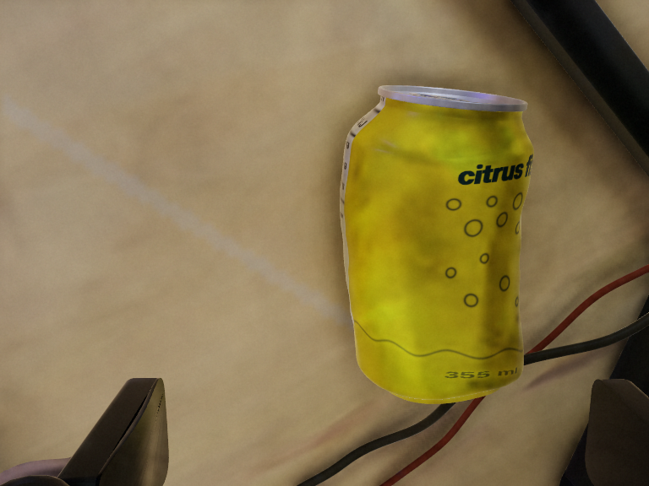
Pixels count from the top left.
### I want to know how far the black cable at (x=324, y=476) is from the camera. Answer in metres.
0.307

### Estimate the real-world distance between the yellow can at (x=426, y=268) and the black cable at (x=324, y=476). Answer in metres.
0.139

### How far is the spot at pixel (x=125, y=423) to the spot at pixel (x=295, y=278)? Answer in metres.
0.170

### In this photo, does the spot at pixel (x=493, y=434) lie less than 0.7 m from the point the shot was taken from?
Yep.

